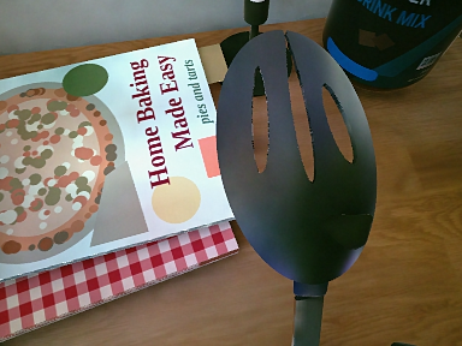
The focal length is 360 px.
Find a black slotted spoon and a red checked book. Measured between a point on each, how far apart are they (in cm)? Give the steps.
Black slotted spoon: pixel (311, 219), depth ≈ 13.2 cm
Red checked book: pixel (53, 293), depth ≈ 30.6 cm
Difference in the image plane ≈ 19.9 cm
Depth difference = 30.6 - 13.2 = 17.4 cm
Total distance = √(difference in the image plane² + depth difference²) = √(19.9² + 17.4²) = 26.4 cm
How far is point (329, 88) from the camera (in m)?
0.147
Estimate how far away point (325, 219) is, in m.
0.133
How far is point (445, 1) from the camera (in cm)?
28.4
